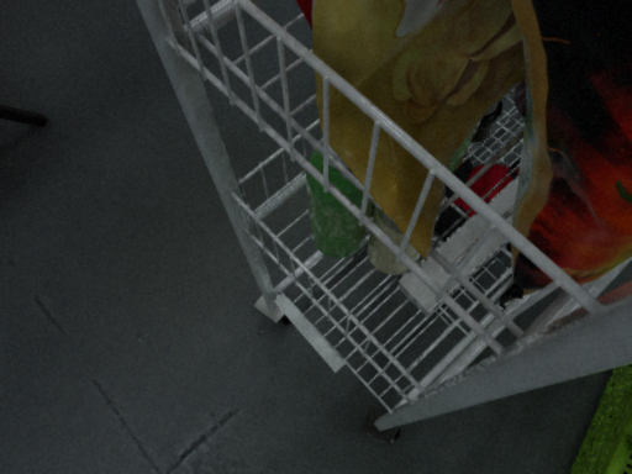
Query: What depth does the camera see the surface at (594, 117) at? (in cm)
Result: 13.8 cm
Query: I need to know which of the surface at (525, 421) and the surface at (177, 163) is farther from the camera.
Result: the surface at (177, 163)
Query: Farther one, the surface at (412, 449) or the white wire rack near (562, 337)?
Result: the surface at (412, 449)
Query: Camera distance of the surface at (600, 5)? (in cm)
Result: 11.4 cm
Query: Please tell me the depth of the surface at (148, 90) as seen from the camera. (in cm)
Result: 107.0 cm
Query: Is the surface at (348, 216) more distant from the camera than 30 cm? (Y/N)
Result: Y
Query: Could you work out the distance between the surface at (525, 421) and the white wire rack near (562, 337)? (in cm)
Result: 76.2 cm
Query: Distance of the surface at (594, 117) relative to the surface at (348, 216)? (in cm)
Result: 29.4 cm
